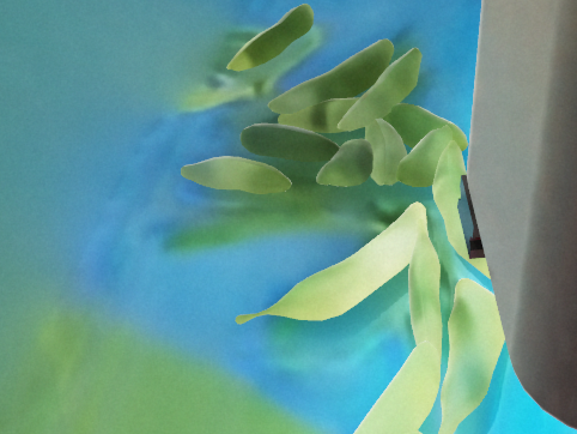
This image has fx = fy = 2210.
- What depth does the camera see the surface at column 487, row 85 at? Answer in a sentence.
- The camera is separated from the surface at column 487, row 85 by 20.6 cm.
- If I'm looking through this camera, how far away is the green pods at column 295, row 108? Answer in a sentence.
- From where the picture was taken, the green pods at column 295, row 108 are about 45.6 cm away.
- How far into the scene is the surface at column 193, row 276, counting from the camera? Answer in a sentence.
- The estimated depth of the surface at column 193, row 276 from the camera is 41.8 cm.
